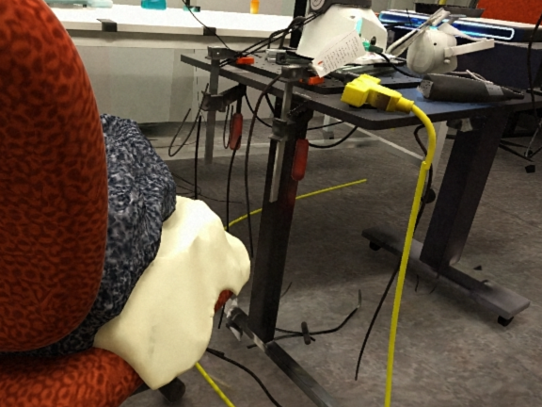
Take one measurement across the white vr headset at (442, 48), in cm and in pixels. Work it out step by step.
True span ≈ 12.5 cm
Edge pixels: (423, 23), (456, 68)
Apparent span = √((456 − 423)² + (68 − 23)²) = 56 px
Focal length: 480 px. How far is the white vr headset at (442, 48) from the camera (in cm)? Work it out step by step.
Distance = focal length × true span / apparent span = 480 × 12.5 / 56 = 107.1 cm
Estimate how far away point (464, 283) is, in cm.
159.6
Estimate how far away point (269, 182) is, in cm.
109.8
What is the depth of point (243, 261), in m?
0.831
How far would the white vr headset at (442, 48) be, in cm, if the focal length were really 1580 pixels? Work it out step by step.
Distance = focal length × true span / apparent span = 1580 × 12.5 / 56 = 352.7 cm
